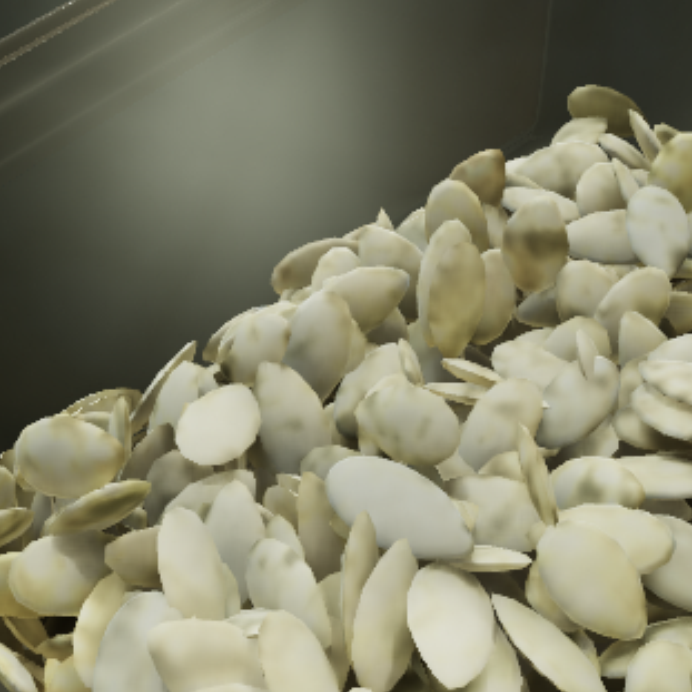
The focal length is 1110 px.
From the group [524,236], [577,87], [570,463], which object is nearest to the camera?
[570,463]

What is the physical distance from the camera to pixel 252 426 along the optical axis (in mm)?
164

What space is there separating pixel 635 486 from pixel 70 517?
0.074 metres

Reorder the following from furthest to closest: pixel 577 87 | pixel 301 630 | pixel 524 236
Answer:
pixel 577 87, pixel 524 236, pixel 301 630

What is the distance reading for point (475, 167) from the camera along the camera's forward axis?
0.194 m

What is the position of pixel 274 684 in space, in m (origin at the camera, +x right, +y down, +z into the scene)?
(-0.008, 0.039, 0.126)

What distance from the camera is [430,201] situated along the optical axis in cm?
18.3

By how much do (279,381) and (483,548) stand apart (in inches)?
1.68

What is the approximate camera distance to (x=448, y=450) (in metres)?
0.151

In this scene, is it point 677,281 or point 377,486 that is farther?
point 677,281

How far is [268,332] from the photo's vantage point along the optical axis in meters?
0.168

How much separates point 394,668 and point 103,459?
45mm

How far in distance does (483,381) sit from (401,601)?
0.134ft

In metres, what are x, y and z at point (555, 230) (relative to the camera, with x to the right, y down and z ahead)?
(0.034, -0.019, 0.178)

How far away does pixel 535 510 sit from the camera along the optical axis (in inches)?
5.94

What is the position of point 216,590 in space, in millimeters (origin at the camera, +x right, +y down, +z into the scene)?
(-16, 31, 140)

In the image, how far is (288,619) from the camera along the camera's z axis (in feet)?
0.430

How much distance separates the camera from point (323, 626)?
13.4cm

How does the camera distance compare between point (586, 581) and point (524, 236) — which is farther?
point (524, 236)

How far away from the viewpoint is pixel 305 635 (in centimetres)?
13.2

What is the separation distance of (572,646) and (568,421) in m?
0.038

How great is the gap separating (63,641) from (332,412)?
0.052 m
